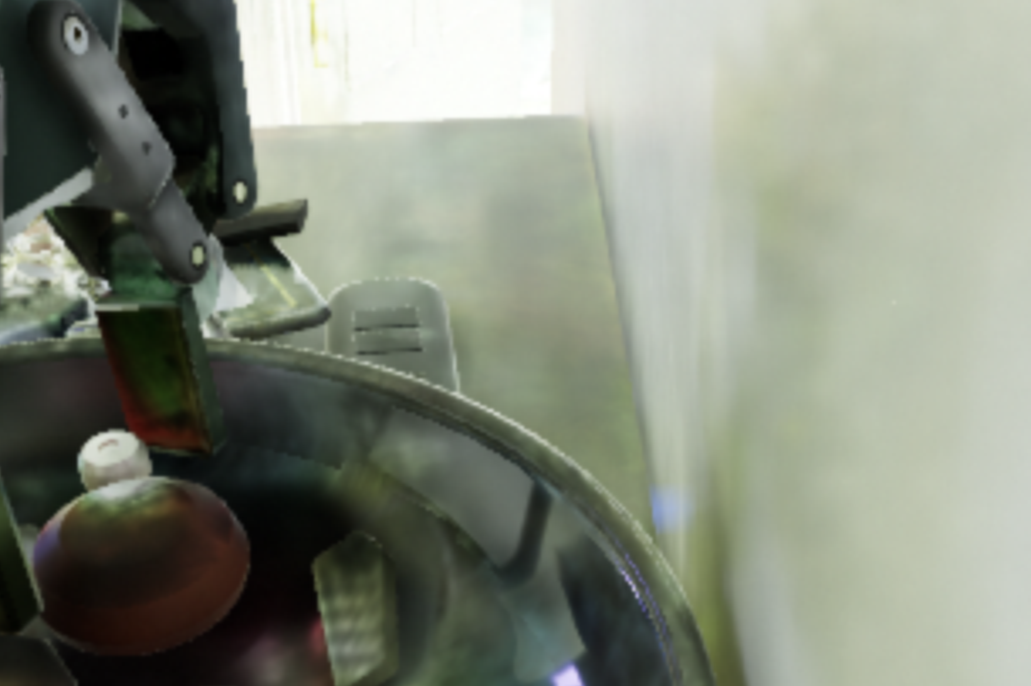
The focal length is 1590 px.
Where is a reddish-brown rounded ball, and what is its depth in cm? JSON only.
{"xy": [153, 586], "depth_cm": 31.2}
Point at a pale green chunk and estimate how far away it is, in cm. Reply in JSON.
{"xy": [360, 582], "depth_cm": 32.1}
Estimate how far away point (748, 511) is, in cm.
24.2
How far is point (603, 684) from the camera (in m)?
0.275
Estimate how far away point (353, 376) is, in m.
0.343
